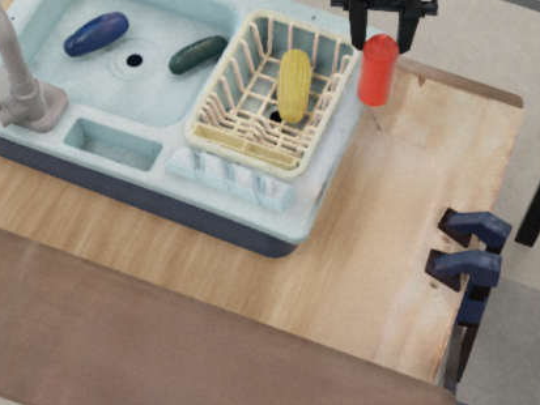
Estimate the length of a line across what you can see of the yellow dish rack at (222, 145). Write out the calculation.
Real size: about 13.0 cm
Edge pixels: (218, 66), (330, 119)
Size in pixels = sqrt((330 - 218)^2 + (119 - 66)^2) = 124 px
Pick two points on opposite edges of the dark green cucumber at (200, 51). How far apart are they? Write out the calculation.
Real size: about 7.0 cm
Edge pixels: (168, 67), (225, 39)
Size in pixels = sqrt((225 - 168)^2 + (67 - 39)^2) = 64 px
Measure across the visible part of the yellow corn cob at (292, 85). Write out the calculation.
Real size: about 3.5 cm
Edge pixels: (277, 84), (309, 88)
Size in pixels = sqrt((309 - 277)^2 + (88 - 84)^2) = 32 px
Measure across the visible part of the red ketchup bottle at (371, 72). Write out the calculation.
Real size: about 3.4 cm
Edge pixels: (359, 70), (394, 76)
Size in pixels = sqrt((394 - 359)^2 + (76 - 70)^2) = 36 px
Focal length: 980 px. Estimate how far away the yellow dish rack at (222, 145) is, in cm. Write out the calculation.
Distance = focal length * real size / size in pixels = 980 * 13.0 / 124 = 102.7 cm
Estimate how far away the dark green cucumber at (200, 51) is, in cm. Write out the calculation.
Distance = focal length * real size / size in pixels = 980 * 7.0 / 64 = 107.2 cm
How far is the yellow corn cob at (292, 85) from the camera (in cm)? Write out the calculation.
Distance = focal length * real size / size in pixels = 980 * 3.5 / 32 = 107.2 cm
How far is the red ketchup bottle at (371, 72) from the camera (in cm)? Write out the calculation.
Distance = focal length * real size / size in pixels = 980 * 3.4 / 36 = 92.6 cm
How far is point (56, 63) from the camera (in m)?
1.078
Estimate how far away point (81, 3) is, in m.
1.124
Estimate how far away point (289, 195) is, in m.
0.932
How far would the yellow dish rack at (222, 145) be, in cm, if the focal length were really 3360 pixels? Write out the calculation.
Distance = focal length * real size / size in pixels = 3360 * 13.0 / 124 = 352.3 cm
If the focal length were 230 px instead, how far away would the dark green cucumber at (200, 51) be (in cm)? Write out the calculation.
Distance = focal length * real size / size in pixels = 230 * 7.0 / 64 = 25.2 cm
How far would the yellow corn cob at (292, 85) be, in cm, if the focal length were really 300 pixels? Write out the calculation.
Distance = focal length * real size / size in pixels = 300 * 3.5 / 32 = 32.8 cm
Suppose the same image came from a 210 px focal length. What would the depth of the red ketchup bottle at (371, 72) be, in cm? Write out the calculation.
Distance = focal length * real size / size in pixels = 210 * 3.4 / 36 = 19.8 cm
